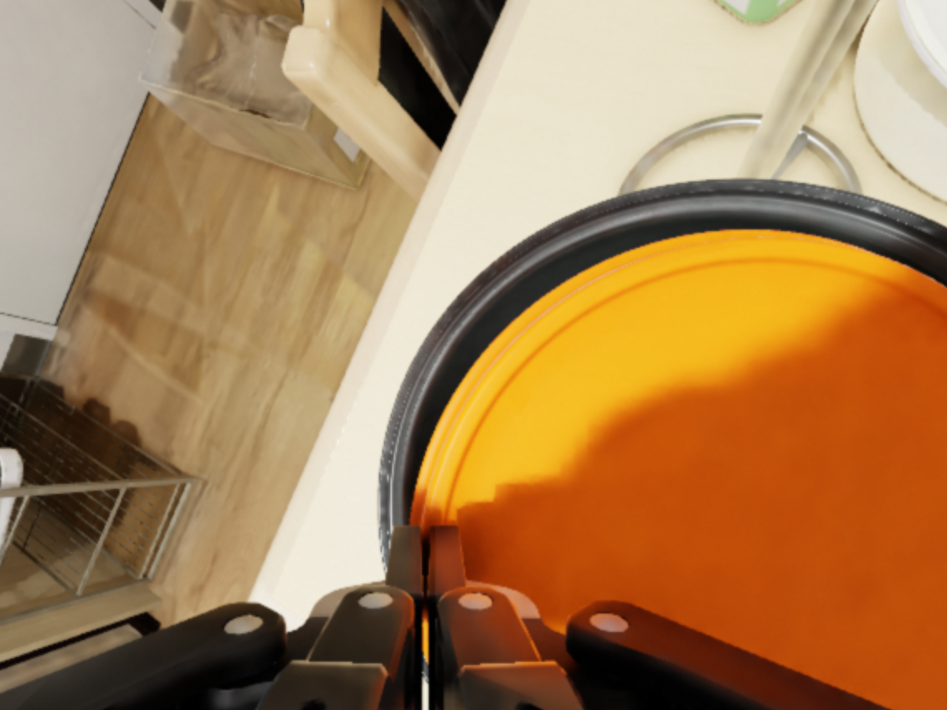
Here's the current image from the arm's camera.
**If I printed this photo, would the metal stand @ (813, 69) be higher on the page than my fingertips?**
Yes.

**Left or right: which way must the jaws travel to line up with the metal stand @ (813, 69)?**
Right.

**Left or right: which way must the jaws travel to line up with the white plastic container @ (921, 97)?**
Right.

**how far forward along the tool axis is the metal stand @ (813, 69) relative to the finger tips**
About 2 in.

